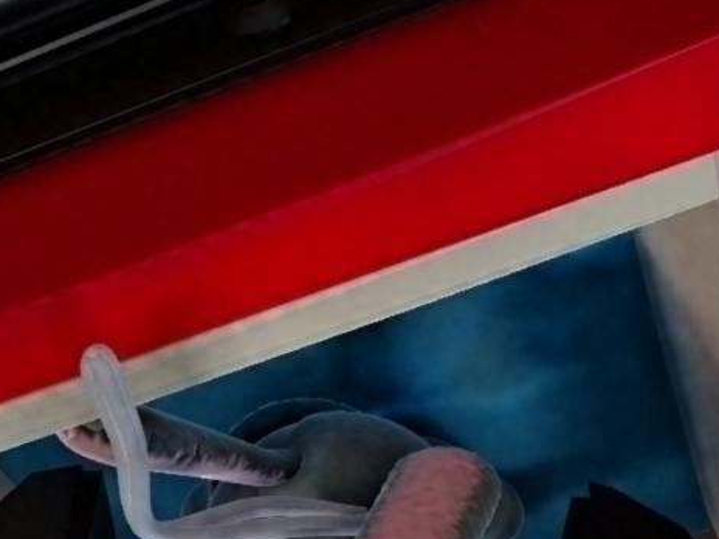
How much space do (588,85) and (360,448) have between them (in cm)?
5.3

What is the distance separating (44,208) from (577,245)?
4.6 cm

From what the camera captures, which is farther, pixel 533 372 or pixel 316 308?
pixel 533 372

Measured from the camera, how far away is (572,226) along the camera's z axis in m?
0.09

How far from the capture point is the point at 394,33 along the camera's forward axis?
0.10m

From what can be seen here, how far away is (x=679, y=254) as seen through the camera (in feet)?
0.39

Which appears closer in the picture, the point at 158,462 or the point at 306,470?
the point at 158,462

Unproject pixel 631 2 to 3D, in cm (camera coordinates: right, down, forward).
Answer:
(2.1, -2.1, 8.6)

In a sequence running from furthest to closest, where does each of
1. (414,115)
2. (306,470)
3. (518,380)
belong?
(518,380), (306,470), (414,115)

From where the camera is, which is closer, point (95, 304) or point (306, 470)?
point (95, 304)

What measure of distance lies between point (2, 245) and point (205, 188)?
2.0cm

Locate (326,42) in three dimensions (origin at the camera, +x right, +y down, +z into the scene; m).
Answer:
(-0.003, -0.020, 0.097)

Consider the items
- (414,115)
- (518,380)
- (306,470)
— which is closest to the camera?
(414,115)

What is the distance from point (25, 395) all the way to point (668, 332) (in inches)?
3.71

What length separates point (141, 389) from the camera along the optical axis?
0.09 meters

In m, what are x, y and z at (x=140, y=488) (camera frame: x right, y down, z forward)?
(-0.018, 0.018, 0.088)

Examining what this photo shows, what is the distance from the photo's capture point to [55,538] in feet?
0.36

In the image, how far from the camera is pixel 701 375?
133mm

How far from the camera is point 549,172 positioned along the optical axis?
85 millimetres

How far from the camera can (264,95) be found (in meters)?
0.10

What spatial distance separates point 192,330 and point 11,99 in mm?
36

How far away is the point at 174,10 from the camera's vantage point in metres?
0.11
